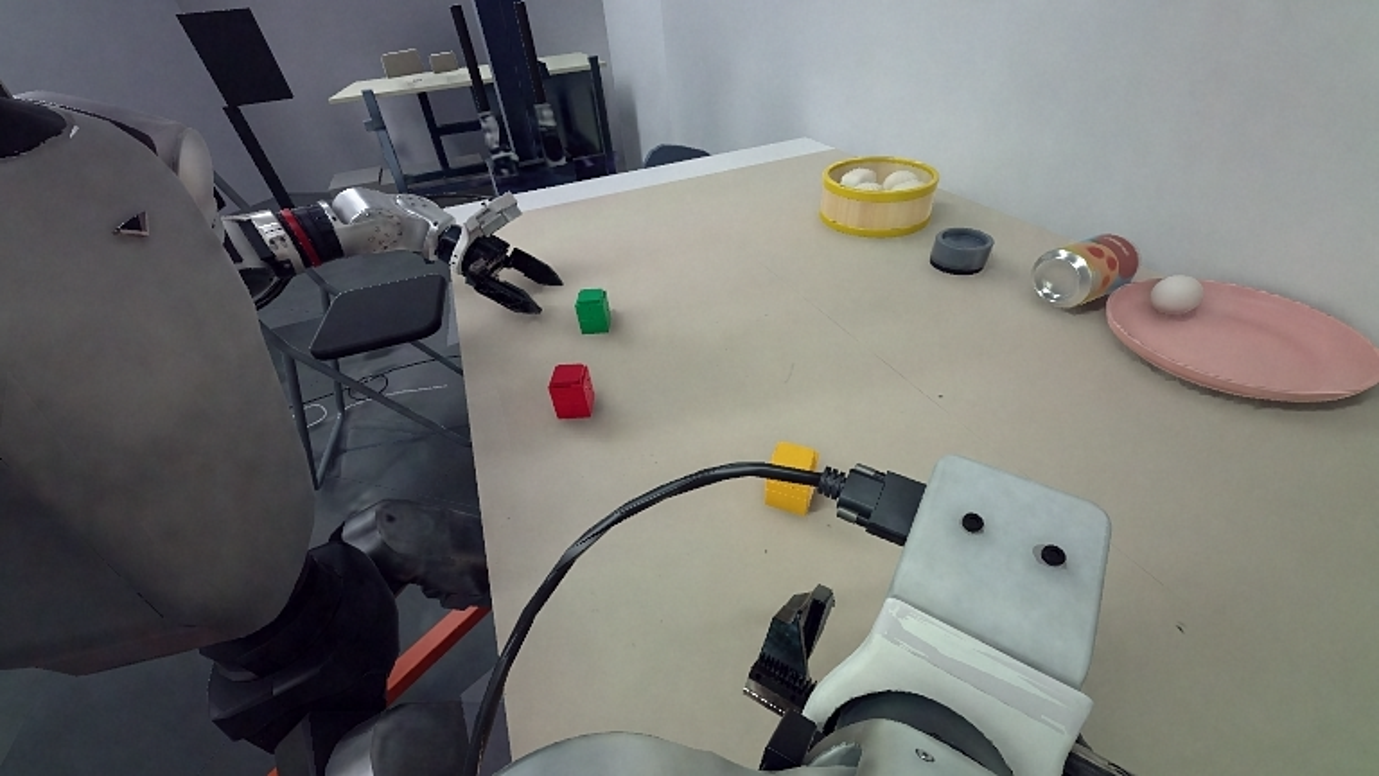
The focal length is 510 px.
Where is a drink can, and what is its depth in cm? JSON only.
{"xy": [1062, 284], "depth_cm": 55.6}
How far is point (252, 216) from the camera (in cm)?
50.3
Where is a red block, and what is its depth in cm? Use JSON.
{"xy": [566, 388], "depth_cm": 46.0}
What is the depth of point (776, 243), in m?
0.748
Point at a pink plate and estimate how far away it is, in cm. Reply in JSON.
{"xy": [1205, 342], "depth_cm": 50.1}
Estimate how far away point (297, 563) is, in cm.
36.4
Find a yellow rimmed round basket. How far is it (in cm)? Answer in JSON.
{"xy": [887, 216], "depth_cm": 71.8}
